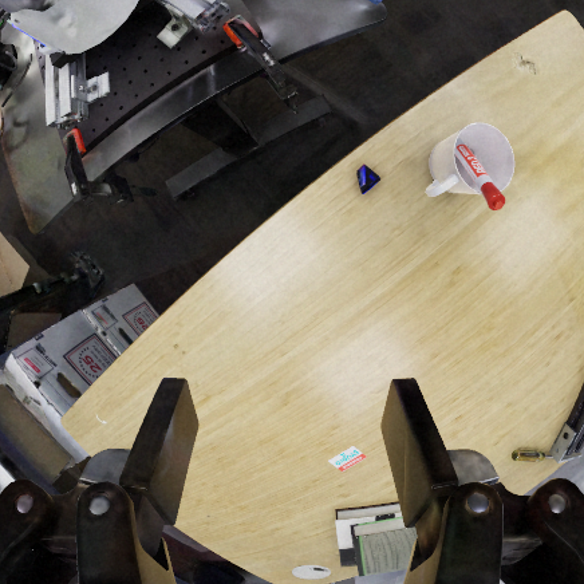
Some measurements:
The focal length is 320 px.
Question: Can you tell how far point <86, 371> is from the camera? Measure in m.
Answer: roughly 0.763 m

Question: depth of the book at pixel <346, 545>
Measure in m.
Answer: roughly 0.487 m

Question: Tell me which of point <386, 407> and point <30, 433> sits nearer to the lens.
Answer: point <386, 407>

